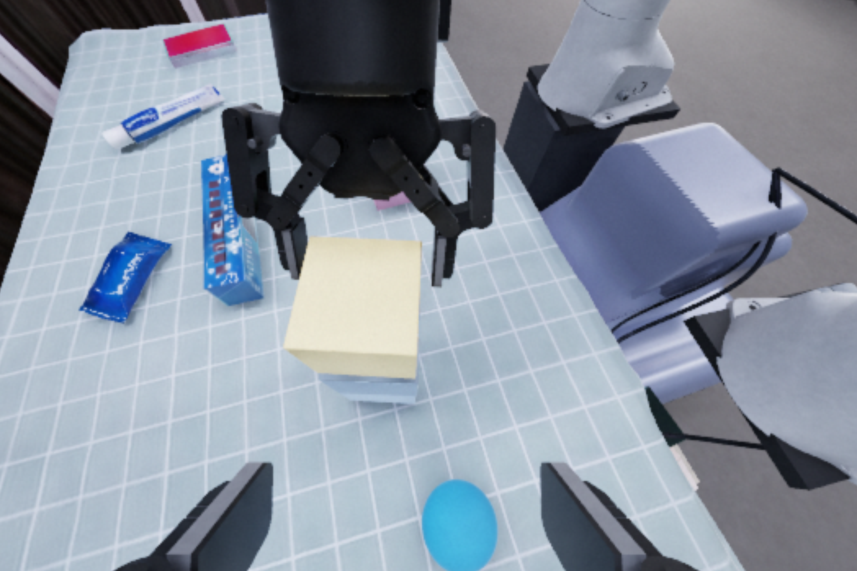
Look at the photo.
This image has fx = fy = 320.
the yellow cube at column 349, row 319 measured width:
0.070m
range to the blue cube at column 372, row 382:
0.228m
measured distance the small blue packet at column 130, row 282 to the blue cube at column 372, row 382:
0.358m
